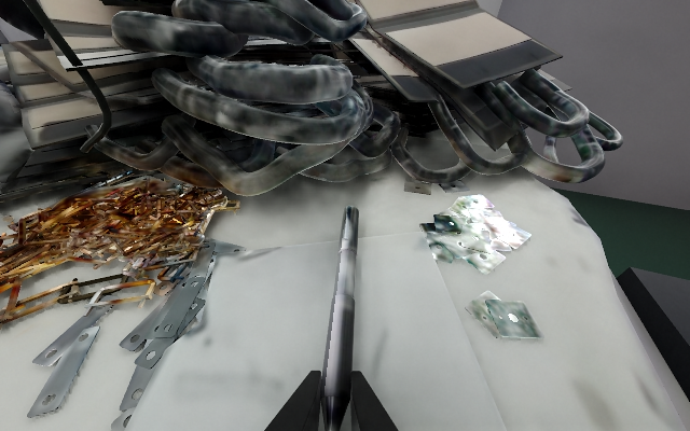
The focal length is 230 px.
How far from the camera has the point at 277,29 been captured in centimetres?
14.3

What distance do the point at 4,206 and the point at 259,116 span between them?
0.905ft

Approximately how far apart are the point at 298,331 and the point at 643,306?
0.721ft

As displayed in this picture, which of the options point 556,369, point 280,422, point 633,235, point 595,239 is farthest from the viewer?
point 633,235

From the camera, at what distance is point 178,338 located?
0.395 feet

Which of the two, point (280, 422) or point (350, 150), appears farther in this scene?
point (350, 150)

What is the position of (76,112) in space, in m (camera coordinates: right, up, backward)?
(-0.270, 0.103, -0.231)

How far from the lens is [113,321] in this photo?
0.418 feet

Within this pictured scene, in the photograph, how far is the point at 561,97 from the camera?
26.4 cm

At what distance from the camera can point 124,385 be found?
10.4 centimetres

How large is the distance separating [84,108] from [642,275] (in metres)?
0.508

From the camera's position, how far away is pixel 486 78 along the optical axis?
9.72 inches

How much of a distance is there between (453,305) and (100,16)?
1.600ft

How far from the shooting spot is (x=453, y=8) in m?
0.337

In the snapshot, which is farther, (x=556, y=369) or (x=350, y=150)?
(x=350, y=150)

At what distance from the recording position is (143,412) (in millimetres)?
95

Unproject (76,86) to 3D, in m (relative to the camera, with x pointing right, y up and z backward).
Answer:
(-0.310, 0.149, -0.266)
